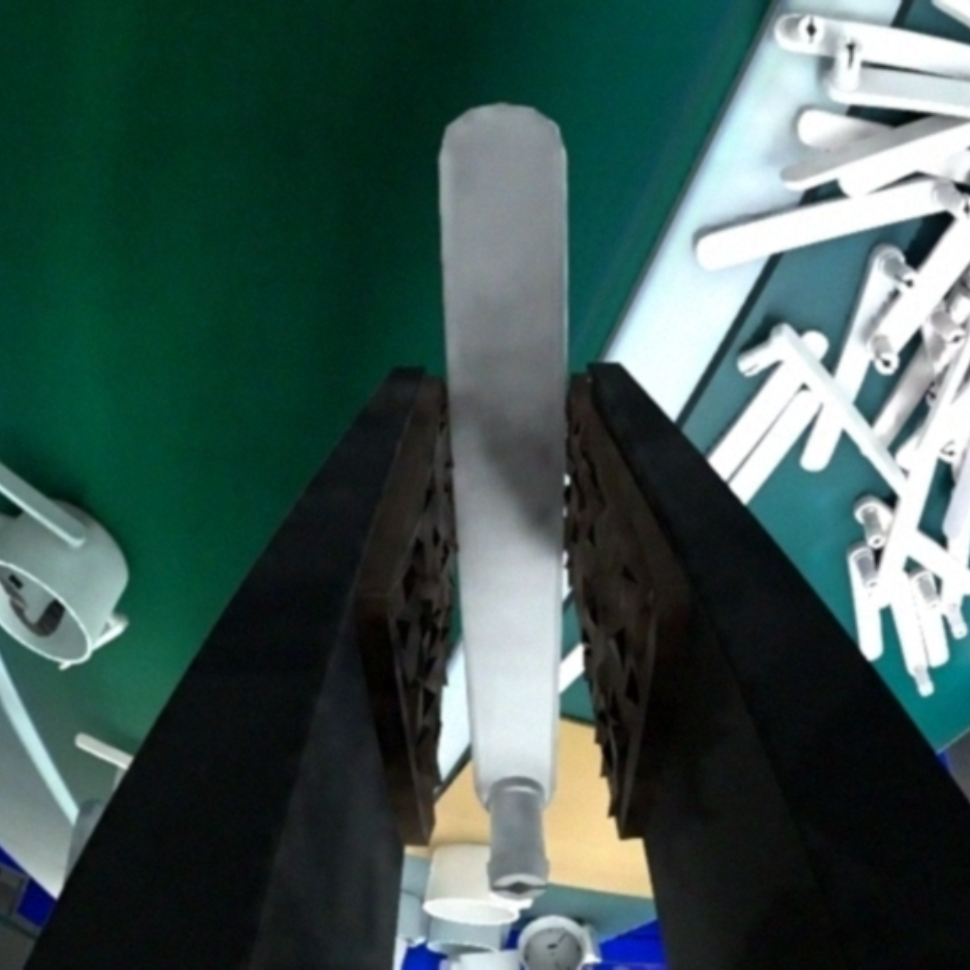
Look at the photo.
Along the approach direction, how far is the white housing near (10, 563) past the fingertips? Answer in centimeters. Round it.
Approx. 17 cm

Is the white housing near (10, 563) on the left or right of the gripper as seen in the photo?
Left

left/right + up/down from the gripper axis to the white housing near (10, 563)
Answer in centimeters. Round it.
Left by 27 cm, down by 13 cm

